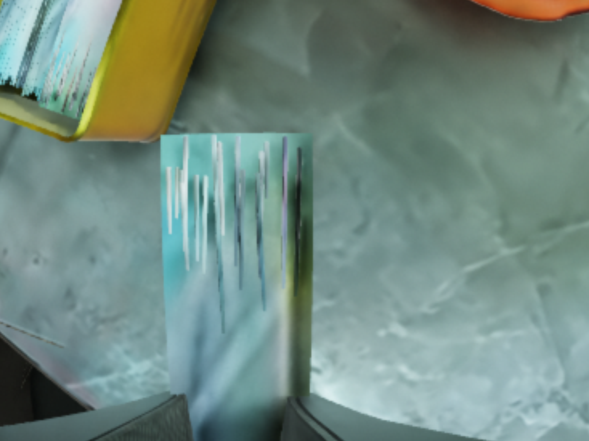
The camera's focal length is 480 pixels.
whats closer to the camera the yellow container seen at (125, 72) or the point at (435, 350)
The yellow container seen at (125, 72).
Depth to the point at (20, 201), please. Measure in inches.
7.5 in.
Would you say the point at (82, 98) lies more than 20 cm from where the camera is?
No.
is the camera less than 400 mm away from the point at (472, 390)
Yes.
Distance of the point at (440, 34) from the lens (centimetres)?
16.1 cm.
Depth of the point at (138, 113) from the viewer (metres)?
0.147 m.
